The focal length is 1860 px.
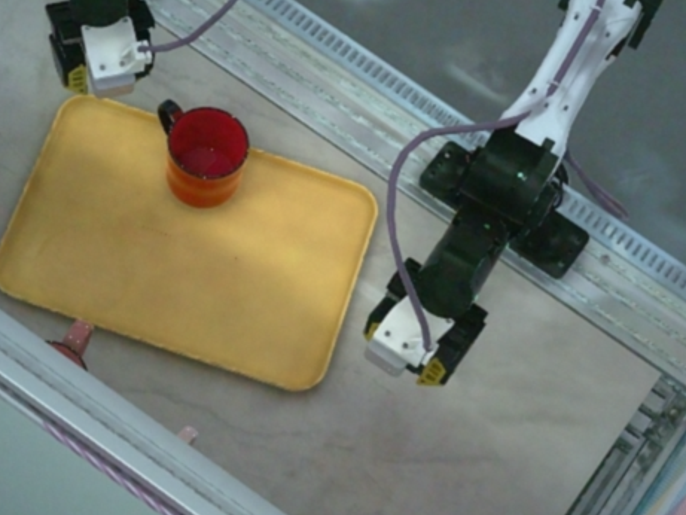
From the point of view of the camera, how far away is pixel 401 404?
6.672ft

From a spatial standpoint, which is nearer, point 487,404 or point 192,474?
point 192,474

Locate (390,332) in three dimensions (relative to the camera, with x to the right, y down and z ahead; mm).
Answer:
(45, 71, 1752)

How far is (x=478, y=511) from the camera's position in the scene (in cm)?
199.3

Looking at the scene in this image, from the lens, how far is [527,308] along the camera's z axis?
210.8 centimetres

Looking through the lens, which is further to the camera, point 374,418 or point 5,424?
point 374,418

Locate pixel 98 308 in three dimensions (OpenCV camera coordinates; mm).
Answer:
(-264, 56, 2021)

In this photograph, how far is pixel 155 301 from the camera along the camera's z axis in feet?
6.677

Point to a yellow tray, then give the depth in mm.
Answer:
[95, 160], 2099 mm

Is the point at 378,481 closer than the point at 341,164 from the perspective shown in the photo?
Yes

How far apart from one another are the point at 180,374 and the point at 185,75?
1.232 feet

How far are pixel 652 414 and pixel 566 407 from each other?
11.2 cm

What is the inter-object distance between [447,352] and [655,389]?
1.380 ft

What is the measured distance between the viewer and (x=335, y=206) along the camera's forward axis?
2120 mm

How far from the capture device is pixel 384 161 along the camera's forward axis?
7.103 ft

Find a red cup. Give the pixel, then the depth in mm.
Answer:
[203,149], 2118 mm

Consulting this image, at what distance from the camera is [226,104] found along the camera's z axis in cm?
216.4

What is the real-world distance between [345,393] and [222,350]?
14.2 centimetres

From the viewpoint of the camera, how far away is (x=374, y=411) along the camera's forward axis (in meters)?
2.025
